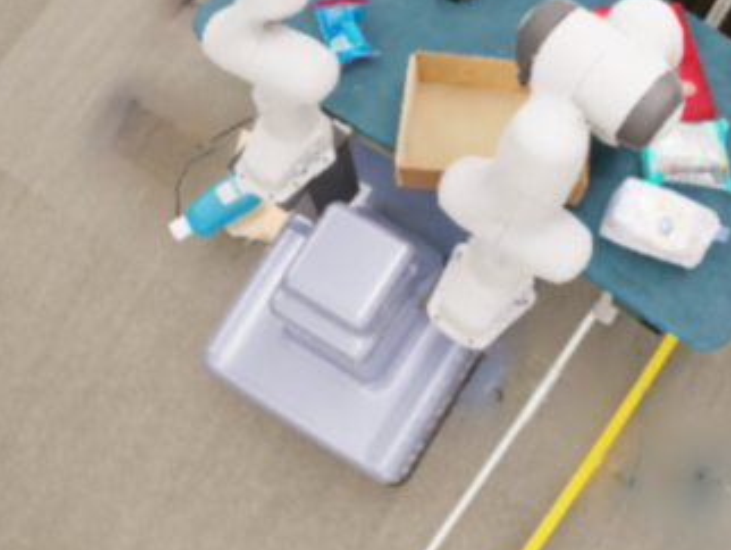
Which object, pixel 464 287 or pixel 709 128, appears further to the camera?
pixel 709 128

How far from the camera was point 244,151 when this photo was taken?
4.807 feet

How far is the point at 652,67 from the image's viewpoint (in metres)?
0.764

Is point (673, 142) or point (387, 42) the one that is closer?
point (673, 142)

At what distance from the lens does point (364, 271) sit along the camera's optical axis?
56.05 inches

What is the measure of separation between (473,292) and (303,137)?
1.461 ft

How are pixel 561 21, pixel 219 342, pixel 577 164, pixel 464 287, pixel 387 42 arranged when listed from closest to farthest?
pixel 561 21, pixel 577 164, pixel 464 287, pixel 387 42, pixel 219 342

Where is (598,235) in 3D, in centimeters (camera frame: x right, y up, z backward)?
(46.7, 8.5, -143.4)

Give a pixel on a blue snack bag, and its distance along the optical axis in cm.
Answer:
[341, 14], 153.6 cm

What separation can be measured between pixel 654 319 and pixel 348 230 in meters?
0.636

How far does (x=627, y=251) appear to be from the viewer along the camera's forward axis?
1.420 metres

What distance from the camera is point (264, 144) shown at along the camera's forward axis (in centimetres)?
142.6

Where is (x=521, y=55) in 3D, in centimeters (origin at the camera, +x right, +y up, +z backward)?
(17.5, 25.9, -82.4)

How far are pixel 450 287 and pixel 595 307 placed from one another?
3.039 ft

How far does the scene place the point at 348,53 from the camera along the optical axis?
154.0cm

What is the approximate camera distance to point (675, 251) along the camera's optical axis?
1310mm

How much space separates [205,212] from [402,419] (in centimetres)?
89.0

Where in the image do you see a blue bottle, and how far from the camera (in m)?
(237, 201), 2.159 m

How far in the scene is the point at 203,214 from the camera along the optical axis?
2157 mm
